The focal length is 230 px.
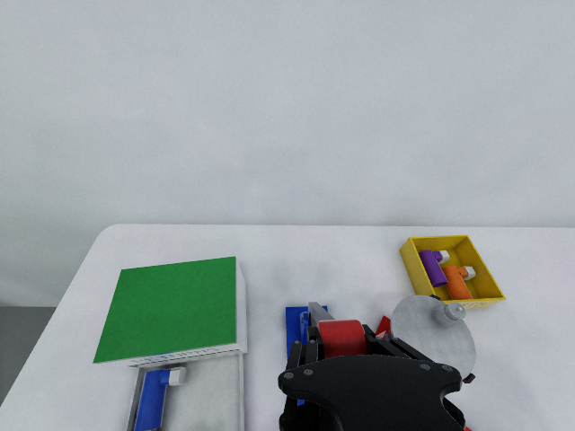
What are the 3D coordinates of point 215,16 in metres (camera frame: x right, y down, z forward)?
(-0.076, -0.208, 0.243)

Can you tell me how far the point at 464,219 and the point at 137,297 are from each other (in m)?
0.660

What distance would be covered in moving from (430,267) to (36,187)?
0.782m

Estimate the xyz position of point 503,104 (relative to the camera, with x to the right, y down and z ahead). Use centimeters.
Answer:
(29.5, -15.2, 31.8)

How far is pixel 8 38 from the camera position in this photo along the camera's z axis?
259 mm

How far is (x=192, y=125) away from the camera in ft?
1.131

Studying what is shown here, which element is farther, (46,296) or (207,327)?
(46,296)

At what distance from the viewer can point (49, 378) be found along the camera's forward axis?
0.366 m

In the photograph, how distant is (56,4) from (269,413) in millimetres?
558

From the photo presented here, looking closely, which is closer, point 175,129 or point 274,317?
point 175,129

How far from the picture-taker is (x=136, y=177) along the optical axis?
0.431m

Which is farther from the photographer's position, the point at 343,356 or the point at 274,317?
the point at 274,317

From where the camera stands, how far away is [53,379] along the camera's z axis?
365 mm

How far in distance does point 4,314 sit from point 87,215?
3.874 ft

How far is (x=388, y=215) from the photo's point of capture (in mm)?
525

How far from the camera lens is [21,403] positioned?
34.7cm

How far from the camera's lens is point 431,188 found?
0.451 metres
